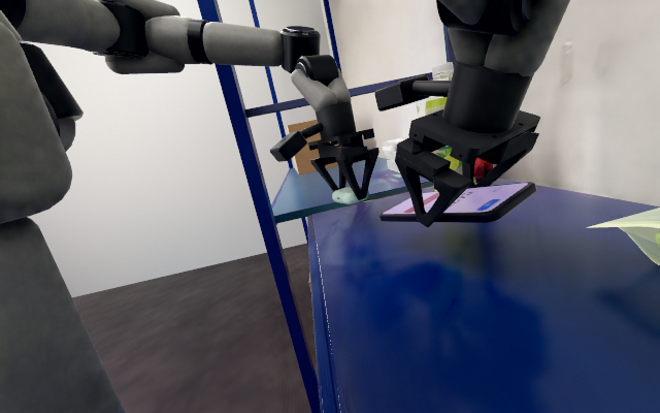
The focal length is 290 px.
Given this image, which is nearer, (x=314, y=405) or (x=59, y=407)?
(x=59, y=407)

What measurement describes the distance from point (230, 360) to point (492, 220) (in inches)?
57.86

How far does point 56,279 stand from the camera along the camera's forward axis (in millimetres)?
203

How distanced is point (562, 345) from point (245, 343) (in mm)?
1538

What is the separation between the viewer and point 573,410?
14.0 cm

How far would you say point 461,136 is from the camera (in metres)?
0.225

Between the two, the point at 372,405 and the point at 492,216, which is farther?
the point at 492,216

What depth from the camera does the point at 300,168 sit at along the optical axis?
1516mm

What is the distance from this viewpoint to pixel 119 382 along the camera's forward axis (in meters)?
1.378

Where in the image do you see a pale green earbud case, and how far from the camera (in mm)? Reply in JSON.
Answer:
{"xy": [342, 197], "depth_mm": 450}

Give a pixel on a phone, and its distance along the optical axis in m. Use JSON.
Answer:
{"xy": [470, 211], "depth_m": 0.253}

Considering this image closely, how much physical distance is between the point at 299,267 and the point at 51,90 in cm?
206.2

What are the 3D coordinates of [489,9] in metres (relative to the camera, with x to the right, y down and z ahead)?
(0.092, -0.113, 0.165)

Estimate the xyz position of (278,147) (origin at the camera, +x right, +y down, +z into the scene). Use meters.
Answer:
(-0.069, -0.080, 0.387)

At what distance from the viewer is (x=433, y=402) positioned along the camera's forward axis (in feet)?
0.520

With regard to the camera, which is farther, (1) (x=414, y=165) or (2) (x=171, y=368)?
(2) (x=171, y=368)

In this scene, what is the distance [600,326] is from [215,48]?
549mm

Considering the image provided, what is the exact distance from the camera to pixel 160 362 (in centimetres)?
145.6

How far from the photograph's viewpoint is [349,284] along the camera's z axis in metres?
0.302
